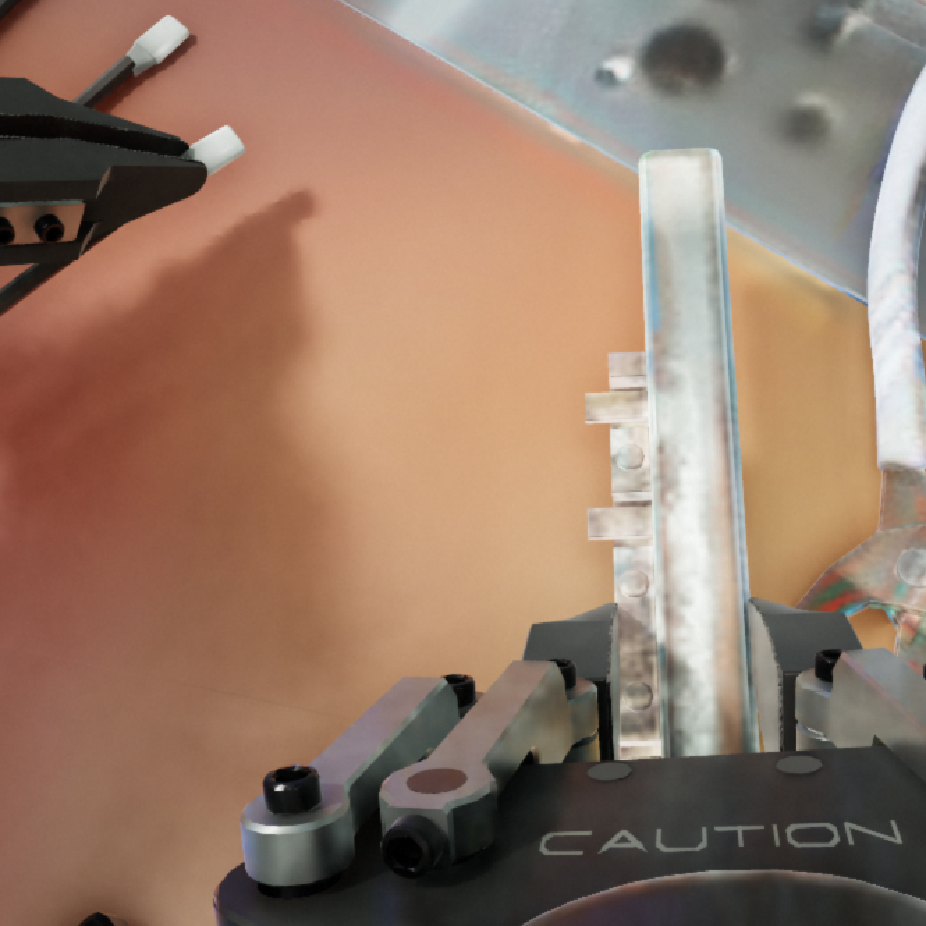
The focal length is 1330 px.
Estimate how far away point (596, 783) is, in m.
0.139
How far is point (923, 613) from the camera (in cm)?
25.5
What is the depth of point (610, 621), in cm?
20.0
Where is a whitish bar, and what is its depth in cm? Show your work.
Location: (670, 677)
Edge pixels: (611, 457), (740, 449)
Apparent size = sqrt((740 - 611)^2 + (457 - 449)^2) = 129 px
Physical size ≈ 2.3 cm
Distance from the camera = focal length * physical size / apparent size = 1330 * 2.3 / 129 = 23.7 cm
